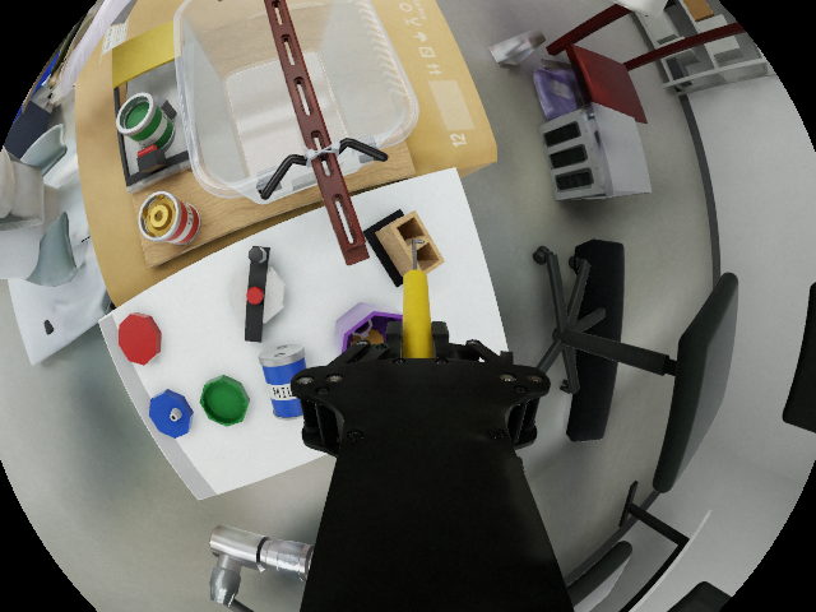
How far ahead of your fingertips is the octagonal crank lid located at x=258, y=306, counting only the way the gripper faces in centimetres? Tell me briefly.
About 13.0cm along the axis.
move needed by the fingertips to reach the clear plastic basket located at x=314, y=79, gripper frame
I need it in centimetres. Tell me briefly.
13.2cm to the left, 26.5cm up and 23.9cm forward to get there.
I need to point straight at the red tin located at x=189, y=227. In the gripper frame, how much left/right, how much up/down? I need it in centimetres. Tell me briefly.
The gripper should go 25.2cm to the left and 7.0cm up.
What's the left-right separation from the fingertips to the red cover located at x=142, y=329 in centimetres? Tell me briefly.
My estimate is 31.6cm to the left.
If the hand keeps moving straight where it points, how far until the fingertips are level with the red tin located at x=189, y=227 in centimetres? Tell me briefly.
Around 13.2cm to go.
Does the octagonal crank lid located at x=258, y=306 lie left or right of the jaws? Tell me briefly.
Pretty sure it's left.
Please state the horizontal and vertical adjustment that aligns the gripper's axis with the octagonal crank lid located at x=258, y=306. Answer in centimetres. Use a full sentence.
It's 16.6cm to the left and 2.4cm down in the gripper's frame.
